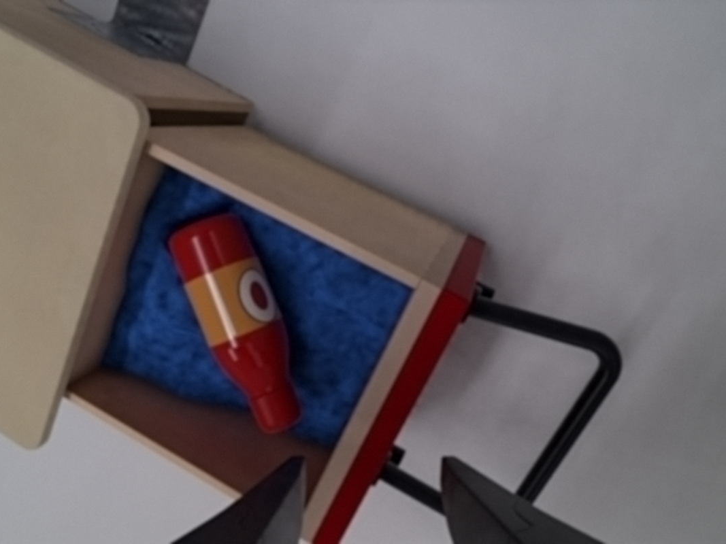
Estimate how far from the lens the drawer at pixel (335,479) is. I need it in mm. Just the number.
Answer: 193
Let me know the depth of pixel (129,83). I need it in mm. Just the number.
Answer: 192
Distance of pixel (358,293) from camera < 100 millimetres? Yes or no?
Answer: no
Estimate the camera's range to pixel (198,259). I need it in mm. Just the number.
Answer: 198
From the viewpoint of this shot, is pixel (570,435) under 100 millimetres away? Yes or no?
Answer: no
